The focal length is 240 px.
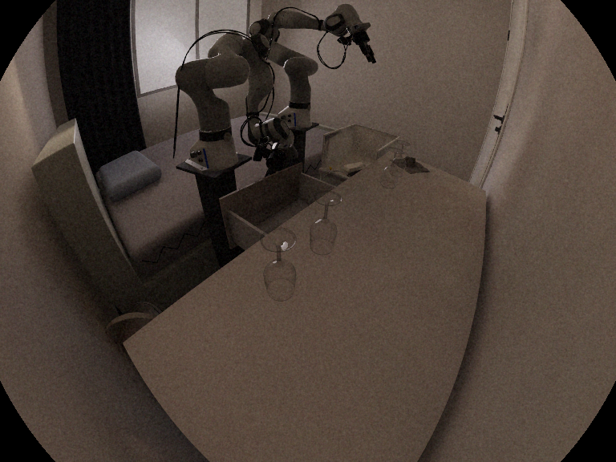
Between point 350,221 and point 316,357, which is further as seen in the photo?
point 350,221

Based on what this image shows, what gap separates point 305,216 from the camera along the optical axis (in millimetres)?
602

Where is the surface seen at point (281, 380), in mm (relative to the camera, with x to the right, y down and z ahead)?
(-40, 222, 300)

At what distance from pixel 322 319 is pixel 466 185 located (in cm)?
87.3

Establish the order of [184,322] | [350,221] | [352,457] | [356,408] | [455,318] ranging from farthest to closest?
[350,221], [455,318], [184,322], [356,408], [352,457]

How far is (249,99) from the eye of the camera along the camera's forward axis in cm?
91.4

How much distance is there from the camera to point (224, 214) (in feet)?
2.300

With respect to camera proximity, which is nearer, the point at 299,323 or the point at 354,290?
the point at 299,323

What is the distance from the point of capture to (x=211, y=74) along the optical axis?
0.558 meters

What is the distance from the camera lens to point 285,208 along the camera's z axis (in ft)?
3.098

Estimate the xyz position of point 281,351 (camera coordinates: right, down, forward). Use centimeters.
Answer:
(-4.2, 19.0, 33.7)

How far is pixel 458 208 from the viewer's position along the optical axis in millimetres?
691

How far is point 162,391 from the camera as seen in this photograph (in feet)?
0.838

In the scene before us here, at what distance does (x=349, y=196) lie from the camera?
0.689 metres

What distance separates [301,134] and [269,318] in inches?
44.39

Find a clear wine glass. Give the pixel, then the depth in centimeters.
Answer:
(318,237), 46.9 centimeters

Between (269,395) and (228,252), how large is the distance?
33.09 inches

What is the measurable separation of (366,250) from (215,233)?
0.738 meters
